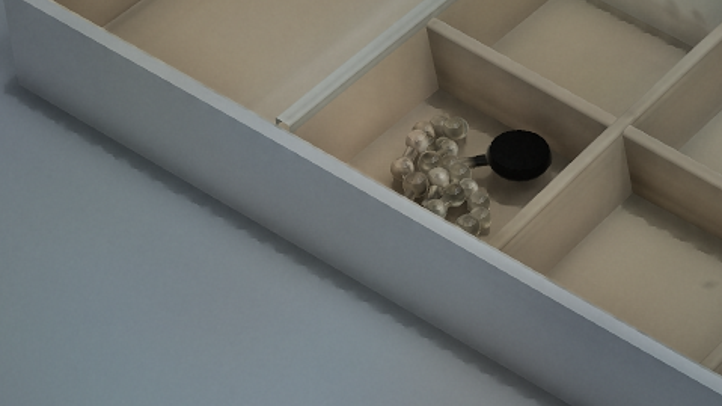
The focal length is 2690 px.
What depth does the camera see the point at (382, 213) at? Round it. Tell me briefly.
48 cm.
What is the depth value of the point at (128, 142)? Round it. Tell me briefly.
52 cm.
From the camera, how far is the beaded accessory seen at (442, 168)? Round it. Tell me briefly.
About 50 cm from the camera.
